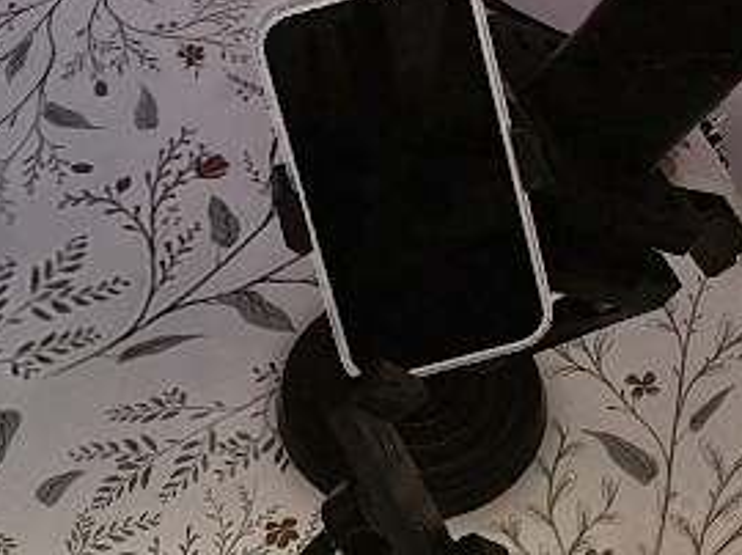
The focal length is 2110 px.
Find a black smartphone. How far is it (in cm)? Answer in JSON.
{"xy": [416, 232], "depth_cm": 72.5}
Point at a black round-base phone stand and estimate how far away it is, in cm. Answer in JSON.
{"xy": [377, 457], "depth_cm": 63.5}
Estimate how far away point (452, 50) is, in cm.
69.5
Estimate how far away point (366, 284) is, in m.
0.733
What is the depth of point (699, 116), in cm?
75.9
